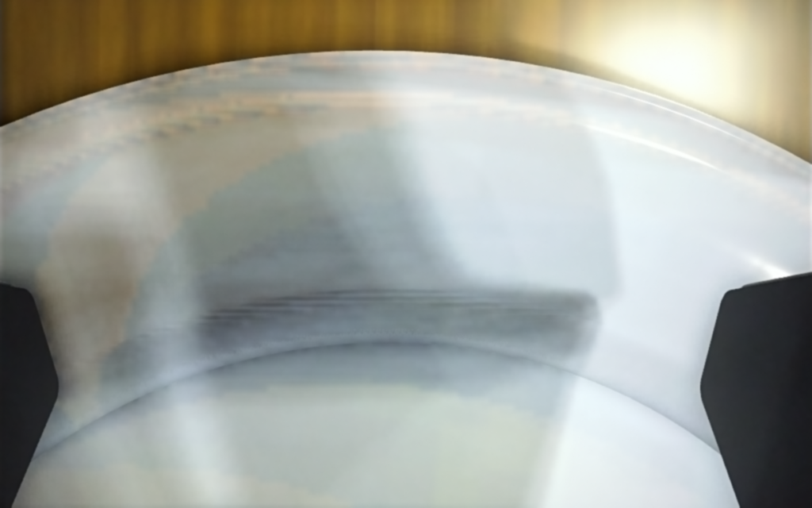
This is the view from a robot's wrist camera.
What's the horizontal offset of the spot at pixel (x=72, y=363) from the tool tip in this view?
32 mm to the left
How big is the sideways gap from the hand to the spot at pixel (x=34, y=253), and which way?
34 mm to the left
Before grasping the spot at pixel (x=226, y=31), does the gripper need to go left? Return a boolean.
true
